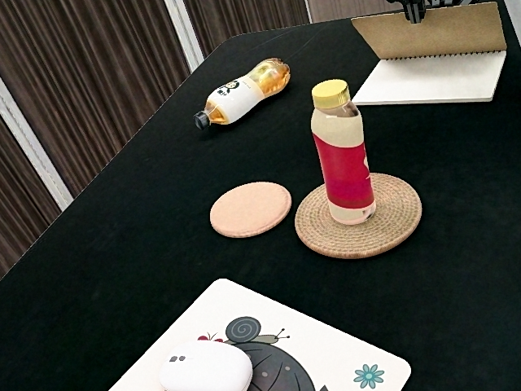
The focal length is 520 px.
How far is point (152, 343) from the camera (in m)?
0.608
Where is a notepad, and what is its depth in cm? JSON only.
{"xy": [450, 40], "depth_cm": 86.8}
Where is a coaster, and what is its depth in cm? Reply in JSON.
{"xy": [273, 207], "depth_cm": 73.0}
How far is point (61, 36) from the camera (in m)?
1.407
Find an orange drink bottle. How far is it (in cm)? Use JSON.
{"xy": [261, 83], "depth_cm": 97.7}
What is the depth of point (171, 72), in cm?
156.6
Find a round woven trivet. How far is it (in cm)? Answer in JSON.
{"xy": [377, 232], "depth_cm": 62.0}
